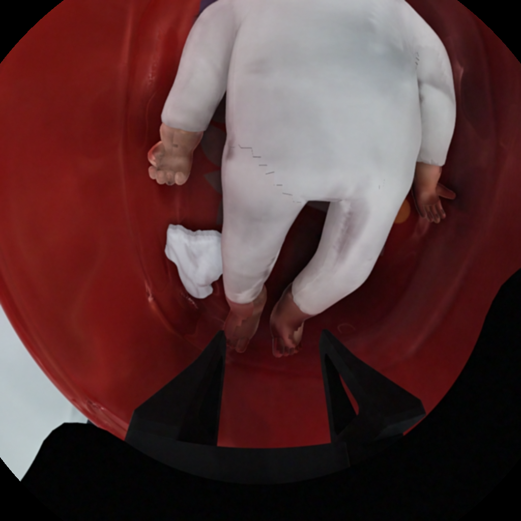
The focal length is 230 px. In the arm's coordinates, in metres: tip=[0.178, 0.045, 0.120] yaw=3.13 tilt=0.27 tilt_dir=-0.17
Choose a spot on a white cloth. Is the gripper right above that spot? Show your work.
White cloth: at (204, 269)
Where the gripper would land: (298, 250)
Offset right in the picture ~ -0.103 m
Offset up in the picture ~ -0.025 m
Picture right, in the arm's axes = (cos(yaw), sin(yaw)) = (cos(3.13), sin(3.13)) = (-1.000, 0.012)
Picture up, in the arm's axes = (-sin(yaw), cos(yaw)) = (-0.012, -1.000)
Move = offset right * picture right + offset up * picture up = -0.103 * (-1.000, 0.012) + (-0.025) * (-0.012, -1.000) = (0.103, 0.024) m
Target = tip + move = (0.178, 0.045) + (0.103, 0.024) = (0.281, 0.069) m
Length of the move = sqrt(0.103**2 + 0.024**2) = 0.106 m
Lined up (within 0.02 m)? 0.106 >= 0.02, so no
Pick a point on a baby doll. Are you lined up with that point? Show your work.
Baby doll: at (335, 105)
Where the gripper would land: (298, 250)
Offset right in the picture ~ 0.024 m
Offset up in the picture ~ 0.132 m
Picture right, in the arm's axes = (cos(yaw), sin(yaw)) = (cos(3.13), sin(3.13)) = (-1.000, 0.012)
Picture up, in the arm's axes = (-sin(yaw), cos(yaw)) = (-0.012, -1.000)
Move = offset right * picture right + offset up * picture up = 0.024 * (-1.000, 0.012) + 0.132 * (-0.012, -1.000) = (-0.026, -0.132) m
Target = tip + move = (0.178, 0.045) + (-0.026, -0.132) = (0.152, -0.087) m
Length of the move = sqrt((-0.026)**2 + (-0.132)**2) = 0.135 m
Lined up (within 0.02 m)? 0.135 >= 0.02, so no
